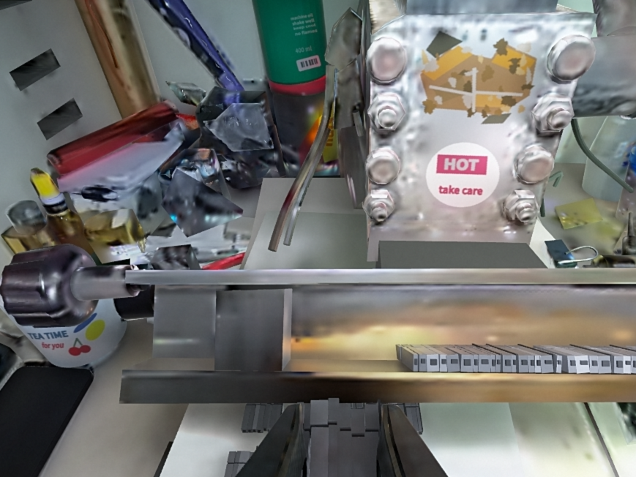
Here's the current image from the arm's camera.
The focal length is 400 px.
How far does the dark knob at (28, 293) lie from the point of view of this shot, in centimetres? 13.9 cm from the camera.
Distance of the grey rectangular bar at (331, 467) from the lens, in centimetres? It's 9.1 cm away.
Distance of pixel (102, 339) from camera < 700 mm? Yep
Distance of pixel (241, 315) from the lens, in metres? It's about 0.135 m away.
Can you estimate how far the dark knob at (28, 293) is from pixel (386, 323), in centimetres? Somewhere around 12.7 cm.
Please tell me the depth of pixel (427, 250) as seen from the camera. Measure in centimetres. 17.7 cm from the camera.
